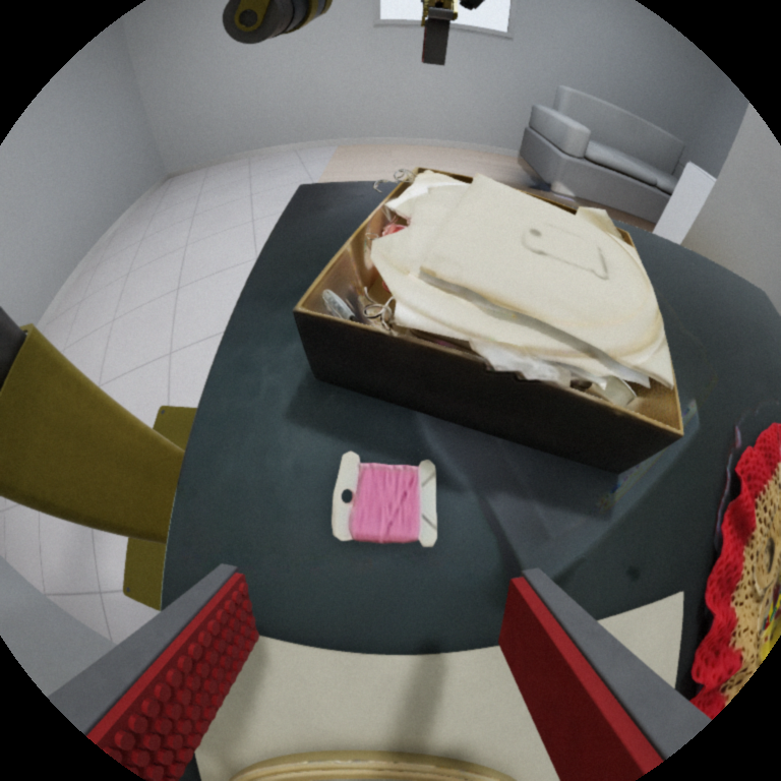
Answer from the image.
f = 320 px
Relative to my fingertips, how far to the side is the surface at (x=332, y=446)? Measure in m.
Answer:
0.023 to the left
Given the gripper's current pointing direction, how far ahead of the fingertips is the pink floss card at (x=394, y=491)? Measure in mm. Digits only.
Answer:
59
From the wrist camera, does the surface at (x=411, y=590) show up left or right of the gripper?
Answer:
right
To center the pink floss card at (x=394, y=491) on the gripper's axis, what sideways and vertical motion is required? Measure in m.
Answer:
0.004 to the right, then 0.014 up
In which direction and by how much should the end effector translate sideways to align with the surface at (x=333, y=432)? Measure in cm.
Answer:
2.3 to the left
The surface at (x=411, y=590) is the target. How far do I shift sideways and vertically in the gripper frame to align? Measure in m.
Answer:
0.011 to the right, then 0.024 down
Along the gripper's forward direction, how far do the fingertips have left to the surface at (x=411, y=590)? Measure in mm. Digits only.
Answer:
45
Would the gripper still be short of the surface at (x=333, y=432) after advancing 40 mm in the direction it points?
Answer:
yes
